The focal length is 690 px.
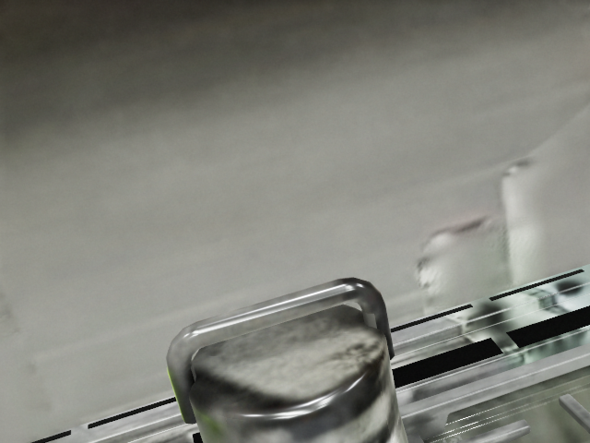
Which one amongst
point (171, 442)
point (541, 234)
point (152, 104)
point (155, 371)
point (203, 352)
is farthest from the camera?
point (541, 234)

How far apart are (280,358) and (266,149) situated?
0.319m

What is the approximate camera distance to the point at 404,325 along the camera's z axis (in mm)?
603

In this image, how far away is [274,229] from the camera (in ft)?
1.854

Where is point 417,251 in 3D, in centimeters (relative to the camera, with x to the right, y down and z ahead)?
(10.6, 2.6, 60.3)

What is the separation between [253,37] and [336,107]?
8.5 centimetres

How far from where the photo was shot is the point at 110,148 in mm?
514

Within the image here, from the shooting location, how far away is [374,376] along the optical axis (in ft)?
0.744

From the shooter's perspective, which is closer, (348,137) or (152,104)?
(152,104)

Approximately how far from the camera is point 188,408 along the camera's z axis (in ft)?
0.787

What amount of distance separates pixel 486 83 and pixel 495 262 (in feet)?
0.533

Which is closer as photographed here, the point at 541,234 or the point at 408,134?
the point at 408,134

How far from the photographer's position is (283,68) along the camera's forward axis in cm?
52.5

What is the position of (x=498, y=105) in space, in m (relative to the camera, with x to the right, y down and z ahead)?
(0.169, -0.096, 0.577)

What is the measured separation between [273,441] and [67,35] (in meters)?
0.364

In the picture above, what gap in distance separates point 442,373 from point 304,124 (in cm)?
22.8

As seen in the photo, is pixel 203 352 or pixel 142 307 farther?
pixel 142 307

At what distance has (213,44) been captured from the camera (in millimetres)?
507

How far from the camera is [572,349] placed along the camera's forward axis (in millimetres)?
562

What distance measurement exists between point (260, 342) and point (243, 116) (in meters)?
0.304

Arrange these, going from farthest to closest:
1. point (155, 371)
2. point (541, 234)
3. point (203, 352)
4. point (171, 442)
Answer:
point (541, 234) > point (155, 371) > point (171, 442) > point (203, 352)

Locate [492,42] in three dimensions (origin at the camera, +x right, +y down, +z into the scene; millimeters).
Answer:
(159, -143, 558)

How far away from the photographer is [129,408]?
0.586 metres
